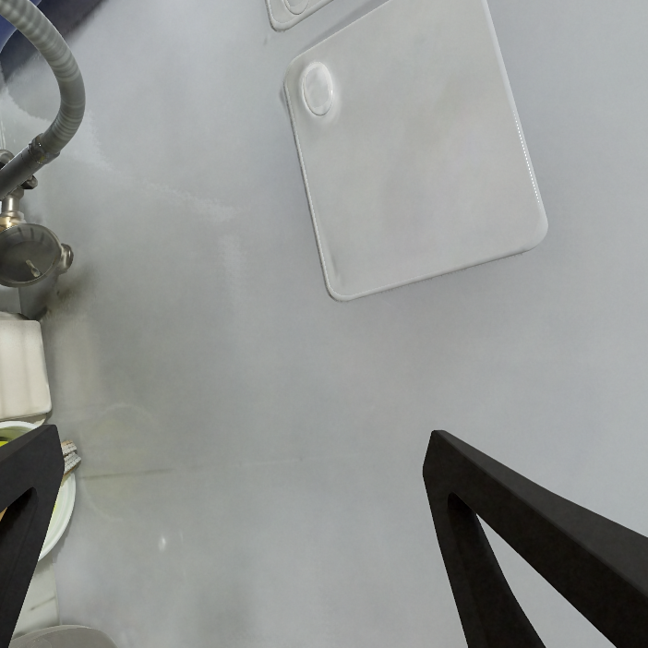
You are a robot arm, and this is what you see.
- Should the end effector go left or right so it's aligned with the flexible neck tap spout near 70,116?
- Easy: left.
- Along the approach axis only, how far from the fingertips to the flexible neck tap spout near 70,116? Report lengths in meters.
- Looks like 0.219 m.
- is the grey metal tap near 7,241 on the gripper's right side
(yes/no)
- No.
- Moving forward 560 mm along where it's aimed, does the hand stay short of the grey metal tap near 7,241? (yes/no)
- No.
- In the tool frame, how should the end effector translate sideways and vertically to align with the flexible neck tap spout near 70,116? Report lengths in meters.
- Go 0.107 m left and 0.060 m up.
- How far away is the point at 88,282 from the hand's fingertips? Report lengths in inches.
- I estimate 15.5 in.
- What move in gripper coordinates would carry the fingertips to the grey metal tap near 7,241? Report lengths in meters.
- Move the gripper 0.216 m left, 0.047 m down and 0.316 m forward.
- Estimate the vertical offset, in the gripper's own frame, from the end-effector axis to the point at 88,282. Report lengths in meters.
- The up/down move of the end effector in its own frame that lines it up with the point at 88,282 is 0.098 m down.
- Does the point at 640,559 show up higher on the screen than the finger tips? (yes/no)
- No.
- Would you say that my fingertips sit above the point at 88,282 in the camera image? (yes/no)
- No.
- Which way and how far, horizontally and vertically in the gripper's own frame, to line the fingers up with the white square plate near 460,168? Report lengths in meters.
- Shift 0.124 m right and 0.033 m up.
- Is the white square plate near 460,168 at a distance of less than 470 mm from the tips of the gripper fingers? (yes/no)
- Yes.
